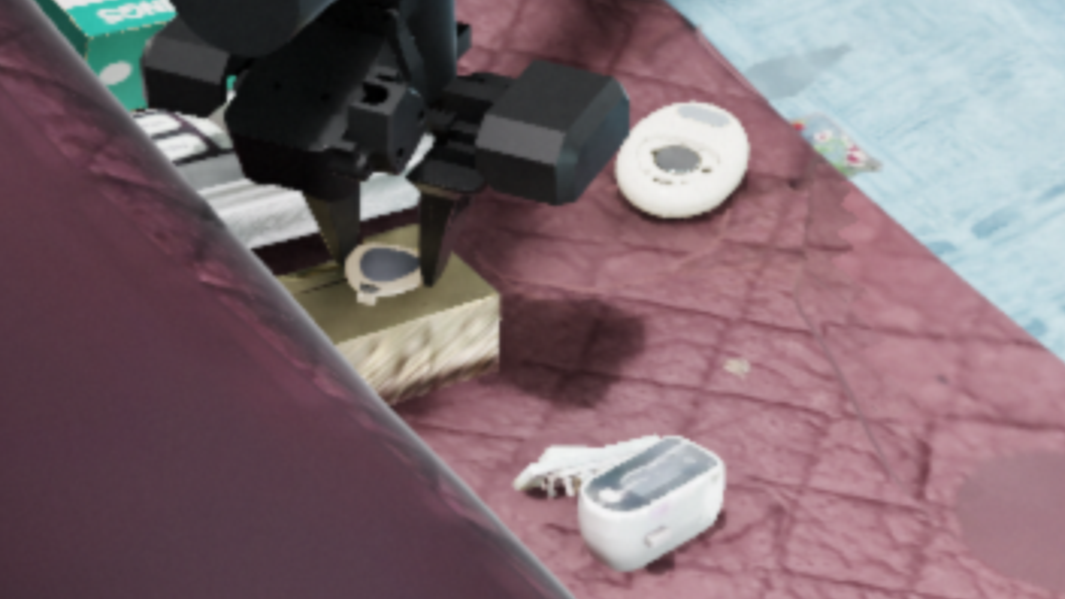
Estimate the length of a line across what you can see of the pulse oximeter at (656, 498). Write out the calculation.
True size ≈ 6.2 cm
Opposite edges: (583, 541), (723, 460)
Size in the image = √((723 - 583)² + (541 - 460)²) = 162 px
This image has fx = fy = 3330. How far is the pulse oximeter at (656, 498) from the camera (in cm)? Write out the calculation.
Distance from the camera = focal length · true size / size in the image = 3330 · 6.2 / 162 = 127.4 cm
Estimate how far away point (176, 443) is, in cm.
112.5
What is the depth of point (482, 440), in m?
1.314
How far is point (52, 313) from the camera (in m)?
1.183
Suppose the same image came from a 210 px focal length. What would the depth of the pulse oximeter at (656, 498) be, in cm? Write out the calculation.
Distance from the camera = focal length · true size / size in the image = 210 · 6.2 / 162 = 8.0 cm
